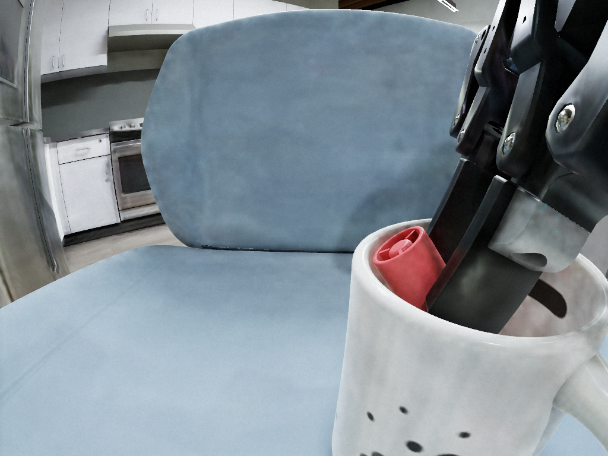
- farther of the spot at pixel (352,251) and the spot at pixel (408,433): The spot at pixel (352,251).
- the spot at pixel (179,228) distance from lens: 36.3 centimeters.
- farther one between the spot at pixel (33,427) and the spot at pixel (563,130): The spot at pixel (33,427).
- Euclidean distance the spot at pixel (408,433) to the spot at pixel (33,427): 18.3 centimeters.
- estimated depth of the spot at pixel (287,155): 34.3 centimeters.
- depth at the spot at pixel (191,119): 34.0 centimeters.
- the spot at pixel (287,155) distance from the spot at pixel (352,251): 13.7 centimeters.
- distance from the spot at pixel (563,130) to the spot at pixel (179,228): 38.7 centimeters.
